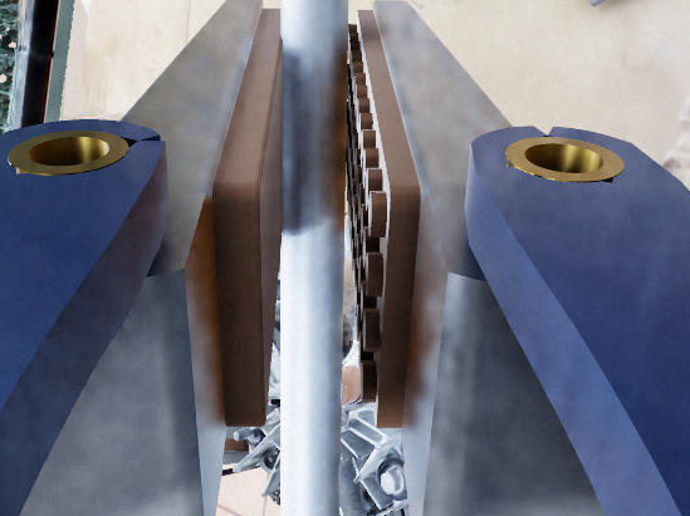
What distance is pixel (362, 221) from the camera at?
Around 6.3 centimetres

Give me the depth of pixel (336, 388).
Around 9.1 centimetres

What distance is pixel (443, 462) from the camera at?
Around 4.6 centimetres

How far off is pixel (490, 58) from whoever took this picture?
Around 38.1 centimetres

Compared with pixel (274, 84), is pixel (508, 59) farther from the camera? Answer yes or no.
Yes

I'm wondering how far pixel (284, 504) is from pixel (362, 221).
Around 4.6 centimetres

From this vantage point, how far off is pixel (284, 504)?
Around 9.4 centimetres

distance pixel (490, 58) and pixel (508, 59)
Around 0.9 centimetres

